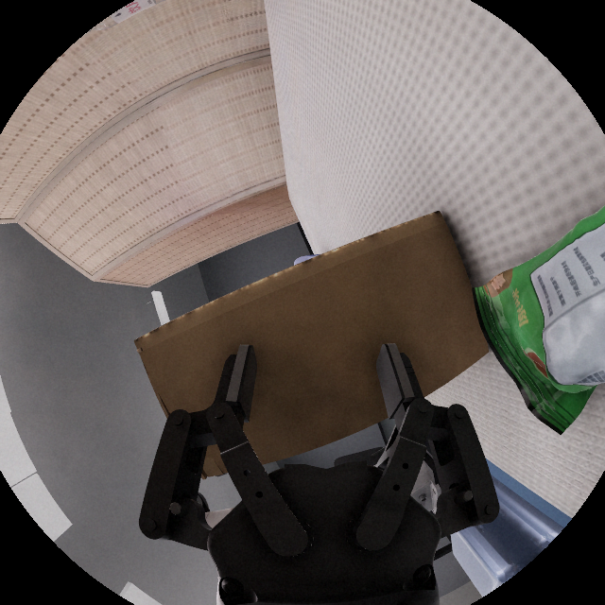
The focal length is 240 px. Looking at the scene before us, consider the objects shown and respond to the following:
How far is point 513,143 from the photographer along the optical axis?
0.216ft

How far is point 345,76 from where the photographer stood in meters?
0.162

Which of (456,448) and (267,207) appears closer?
(456,448)

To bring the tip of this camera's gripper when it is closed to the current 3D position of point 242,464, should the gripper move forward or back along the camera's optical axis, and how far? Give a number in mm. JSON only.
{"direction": "back", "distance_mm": 65}

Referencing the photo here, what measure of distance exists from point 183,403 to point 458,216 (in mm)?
238

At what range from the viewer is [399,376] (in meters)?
0.105

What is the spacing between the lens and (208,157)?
24.75 inches

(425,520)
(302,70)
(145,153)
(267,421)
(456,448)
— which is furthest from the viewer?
(145,153)

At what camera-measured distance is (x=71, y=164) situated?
38.8cm

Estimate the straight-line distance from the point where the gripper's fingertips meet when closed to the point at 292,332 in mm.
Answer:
23

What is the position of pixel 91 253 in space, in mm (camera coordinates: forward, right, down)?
(697, -874, -201)

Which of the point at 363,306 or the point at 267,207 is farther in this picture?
the point at 267,207

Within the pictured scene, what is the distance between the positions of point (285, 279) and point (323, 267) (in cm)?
2.5

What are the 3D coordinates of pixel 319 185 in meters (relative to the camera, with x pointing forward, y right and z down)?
(0.448, 0.034, -0.239)

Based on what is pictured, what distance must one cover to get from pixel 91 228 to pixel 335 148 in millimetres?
899

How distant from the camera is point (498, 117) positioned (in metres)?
0.065

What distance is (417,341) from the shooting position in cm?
14.7

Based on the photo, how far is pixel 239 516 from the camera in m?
0.056

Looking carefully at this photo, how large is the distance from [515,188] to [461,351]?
11.9 centimetres

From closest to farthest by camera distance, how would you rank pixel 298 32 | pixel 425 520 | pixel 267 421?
pixel 425 520 → pixel 267 421 → pixel 298 32

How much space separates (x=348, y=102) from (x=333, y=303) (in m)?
0.222

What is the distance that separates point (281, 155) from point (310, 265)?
2.493 ft

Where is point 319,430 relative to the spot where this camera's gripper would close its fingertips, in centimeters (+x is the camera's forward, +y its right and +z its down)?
(1.3, 0.2, 5.7)

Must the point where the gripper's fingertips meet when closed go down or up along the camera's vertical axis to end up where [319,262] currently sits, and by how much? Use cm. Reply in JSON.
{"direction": "up", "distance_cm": 5.4}

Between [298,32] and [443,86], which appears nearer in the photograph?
[443,86]

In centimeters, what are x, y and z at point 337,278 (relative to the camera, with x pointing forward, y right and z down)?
(14.8, 2.2, -1.5)

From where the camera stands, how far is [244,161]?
69.4 cm
